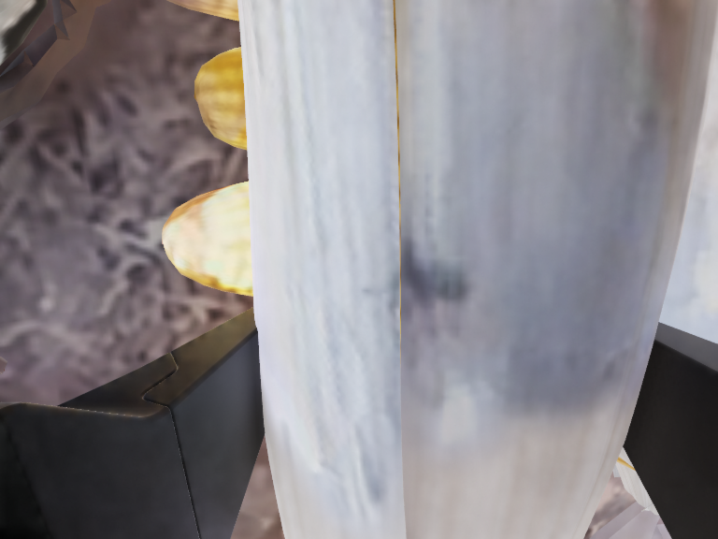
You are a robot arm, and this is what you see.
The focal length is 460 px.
In this image, the depth of pixel (47, 513) is roughly 41 millimeters.
The estimated depth of pixel (2, 125) from the camera is 170 millimeters.
The range from the camera to pixel (272, 13) is 64 millimeters.
